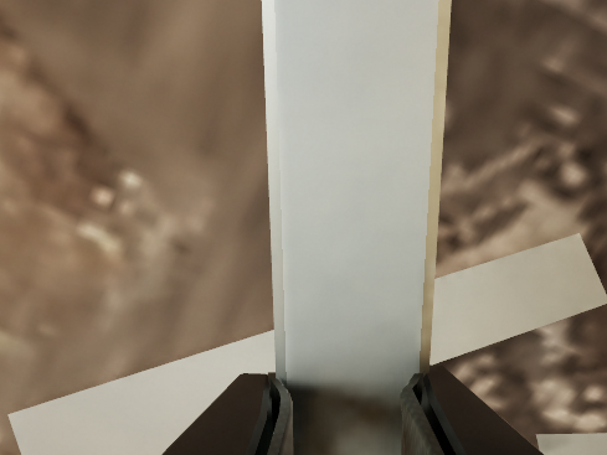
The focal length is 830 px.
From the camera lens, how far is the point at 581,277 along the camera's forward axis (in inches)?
6.40

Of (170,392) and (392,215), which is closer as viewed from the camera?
(392,215)

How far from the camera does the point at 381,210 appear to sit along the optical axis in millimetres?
83

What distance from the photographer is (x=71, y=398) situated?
180 millimetres

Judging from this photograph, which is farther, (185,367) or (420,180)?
(185,367)

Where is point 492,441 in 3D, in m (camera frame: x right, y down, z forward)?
(0.016, 0.018, 0.069)

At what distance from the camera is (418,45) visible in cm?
7.6

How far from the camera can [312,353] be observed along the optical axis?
0.296 feet

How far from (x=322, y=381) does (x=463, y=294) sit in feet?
0.260

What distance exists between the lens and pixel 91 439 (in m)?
0.186

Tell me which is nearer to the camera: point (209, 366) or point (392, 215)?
point (392, 215)

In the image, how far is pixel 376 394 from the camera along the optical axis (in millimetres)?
92

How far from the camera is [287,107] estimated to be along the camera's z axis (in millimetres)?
79

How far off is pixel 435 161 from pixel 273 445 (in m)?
0.031

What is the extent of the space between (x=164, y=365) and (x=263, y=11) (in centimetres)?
11.4

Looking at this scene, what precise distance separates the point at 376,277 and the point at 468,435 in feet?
0.069

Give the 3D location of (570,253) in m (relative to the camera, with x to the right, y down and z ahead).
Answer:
(0.052, 0.005, 0.160)

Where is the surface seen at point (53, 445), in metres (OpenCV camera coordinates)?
(-0.056, 0.049, 0.187)

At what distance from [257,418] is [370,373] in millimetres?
17

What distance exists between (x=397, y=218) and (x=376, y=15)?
0.020 meters

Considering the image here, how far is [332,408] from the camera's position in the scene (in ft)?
0.306
